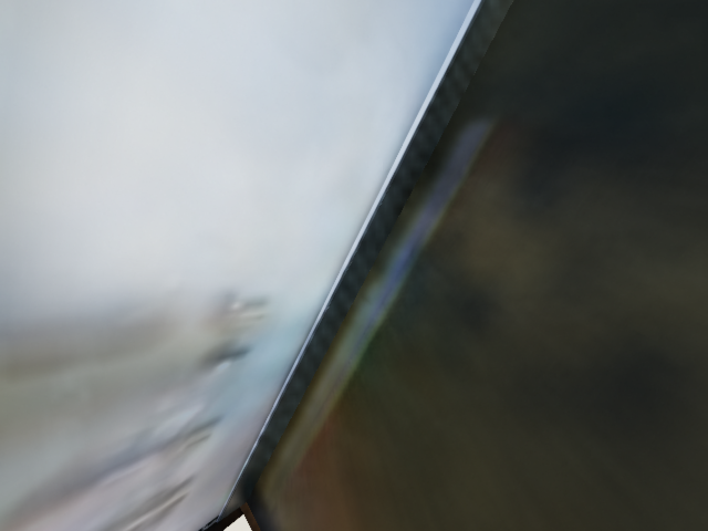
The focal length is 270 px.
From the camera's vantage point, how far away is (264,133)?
1.316 feet

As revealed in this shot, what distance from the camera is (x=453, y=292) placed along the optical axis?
27.31 inches

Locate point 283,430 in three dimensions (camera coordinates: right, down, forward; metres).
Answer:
(-0.266, 0.626, 1.011)

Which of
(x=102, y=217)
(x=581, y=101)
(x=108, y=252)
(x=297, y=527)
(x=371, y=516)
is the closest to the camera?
(x=102, y=217)

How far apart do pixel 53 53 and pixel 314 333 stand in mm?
709

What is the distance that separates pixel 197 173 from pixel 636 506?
0.922 m

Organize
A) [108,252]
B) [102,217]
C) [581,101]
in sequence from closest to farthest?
[102,217] → [108,252] → [581,101]

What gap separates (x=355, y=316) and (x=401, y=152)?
504mm

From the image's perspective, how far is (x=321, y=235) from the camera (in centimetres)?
61.5

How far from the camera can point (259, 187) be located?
440mm

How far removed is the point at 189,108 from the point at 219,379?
0.549 meters

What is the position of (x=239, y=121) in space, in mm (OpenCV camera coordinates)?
(-157, -198, 367)

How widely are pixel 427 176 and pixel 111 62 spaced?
66.9 centimetres

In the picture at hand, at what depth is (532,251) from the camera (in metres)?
0.600

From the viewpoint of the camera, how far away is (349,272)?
76.5cm

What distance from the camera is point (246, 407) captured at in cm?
75.9

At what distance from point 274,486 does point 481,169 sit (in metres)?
1.305

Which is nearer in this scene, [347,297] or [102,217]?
[102,217]

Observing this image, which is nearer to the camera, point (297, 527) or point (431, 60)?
point (431, 60)

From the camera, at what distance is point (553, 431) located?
55.7 cm

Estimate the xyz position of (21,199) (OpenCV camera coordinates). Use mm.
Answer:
(-325, -64, 261)

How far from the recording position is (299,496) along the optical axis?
0.951 meters

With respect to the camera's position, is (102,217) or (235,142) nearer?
(102,217)
